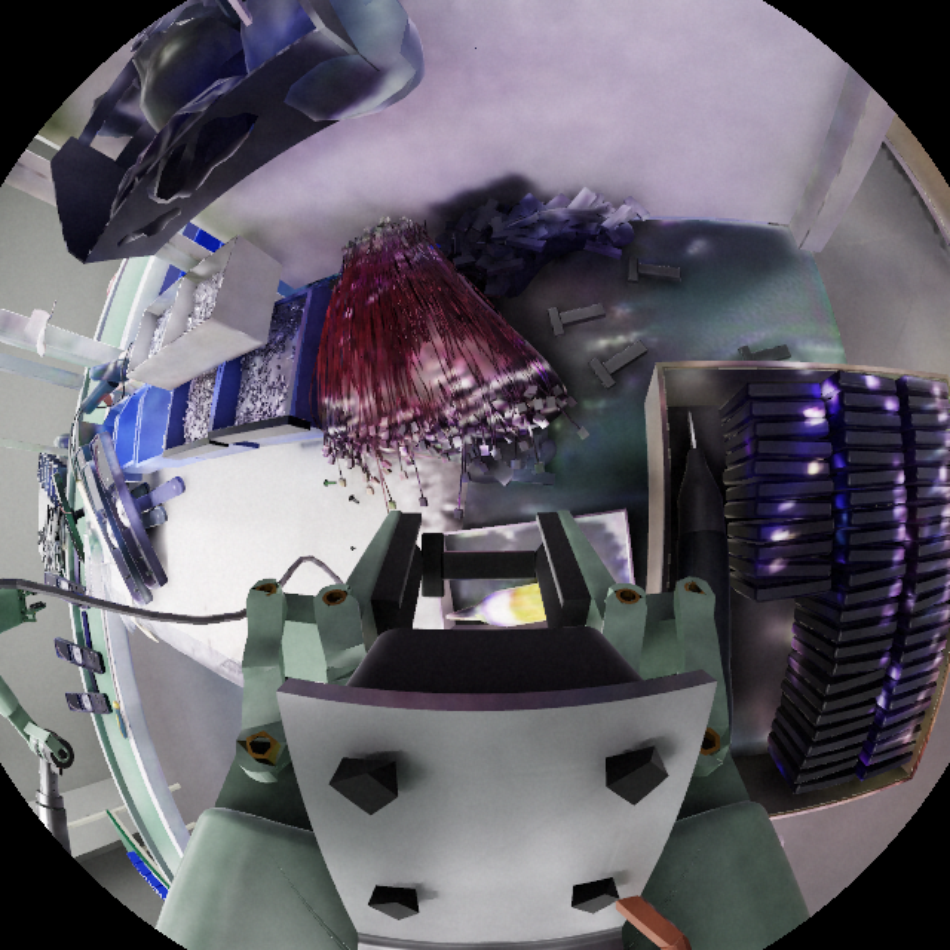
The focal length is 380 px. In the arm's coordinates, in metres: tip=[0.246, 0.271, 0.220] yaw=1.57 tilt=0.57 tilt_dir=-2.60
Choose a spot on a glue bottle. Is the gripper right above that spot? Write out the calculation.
Glue bottle: at (515, 609)
Going straight down, the gripper lands at: (535, 525)
Offset right in the image ≈ -0.009 m
Offset up in the image ≈ -0.054 m
Image right, in the arm's axes = (cos(yaw), sin(yaw)) = (cos(1.57), sin(1.57)) = (0.001, 1.000)
Image up, in the arm's axes = (-sin(yaw), cos(yaw)) = (-1.000, 0.001)
Move = offset right * image right + offset up * image up = -0.009 * (0.001, 1.000) + (-0.054) * (-1.000, 0.001) = (0.054, -0.009) m
New position = tip + move = (0.246, 0.271) + (0.054, -0.009) = (0.300, 0.262) m
Length of the move = sqrt(0.054^2 + (-0.009)^2) = 0.055 m
Lined up (within 0.02 m)? 0.055 >= 0.02, so no
